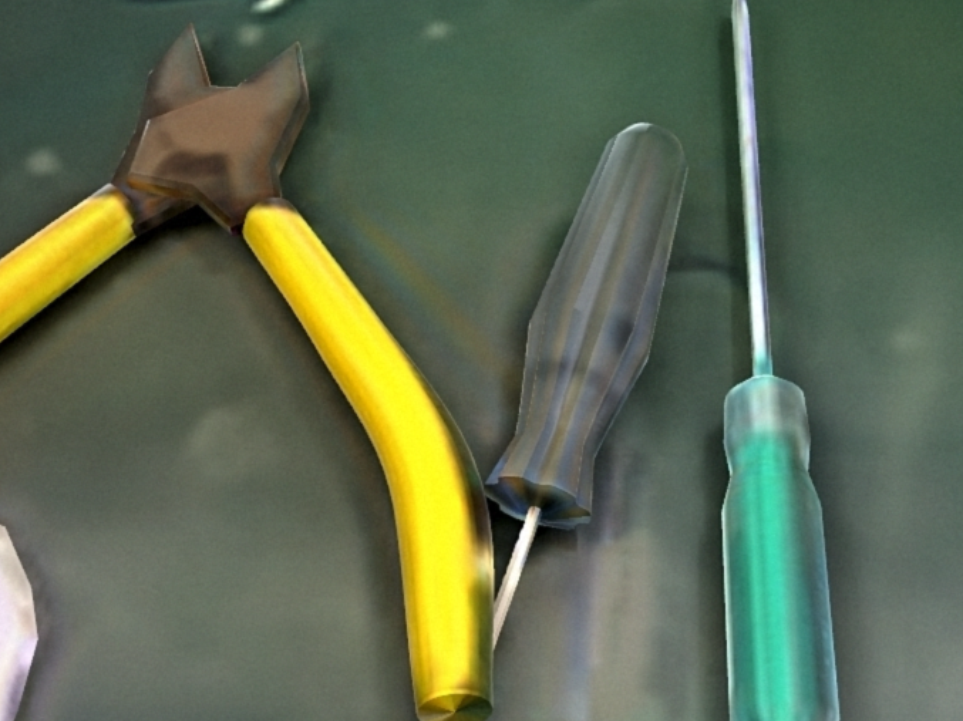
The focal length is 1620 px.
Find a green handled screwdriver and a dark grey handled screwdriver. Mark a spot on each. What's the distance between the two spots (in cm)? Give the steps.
Green handled screwdriver: pixel (767, 600), depth ≈ 19.0 cm
Dark grey handled screwdriver: pixel (626, 279), depth ≈ 21.1 cm
Offset in the image plane ≈ 4.3 cm
Depth offset = 21.1 - 19.0 = 2.1 cm
Total distance = sqrt(offset in the image plane^2 + depth offset^2) = sqrt(4.3^2 + 2.1^2) = 4.8 cm
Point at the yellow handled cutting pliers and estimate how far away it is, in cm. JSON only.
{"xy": [418, 460], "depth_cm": 20.1}
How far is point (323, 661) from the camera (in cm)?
20.4
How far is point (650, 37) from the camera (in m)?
0.26
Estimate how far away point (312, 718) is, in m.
0.20
